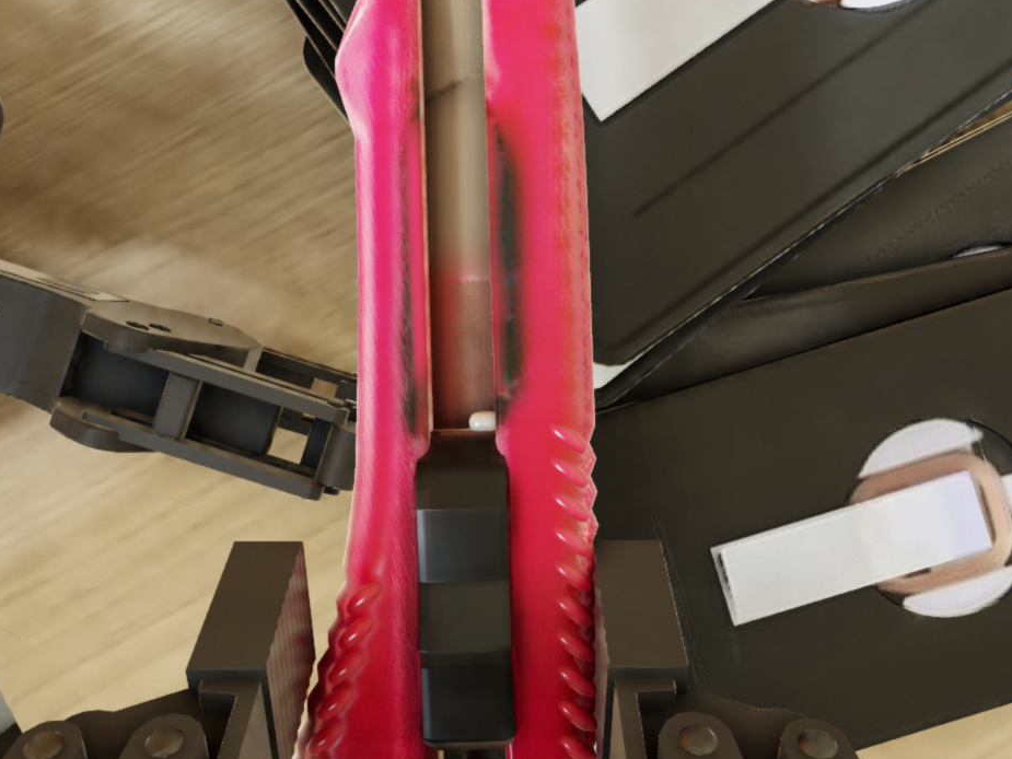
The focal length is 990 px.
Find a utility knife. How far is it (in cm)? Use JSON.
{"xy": [455, 608], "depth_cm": 10.6}
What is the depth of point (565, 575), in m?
0.109
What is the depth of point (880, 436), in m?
0.255
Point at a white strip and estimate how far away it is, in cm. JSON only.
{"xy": [888, 527], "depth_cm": 25.3}
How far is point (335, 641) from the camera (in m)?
0.111
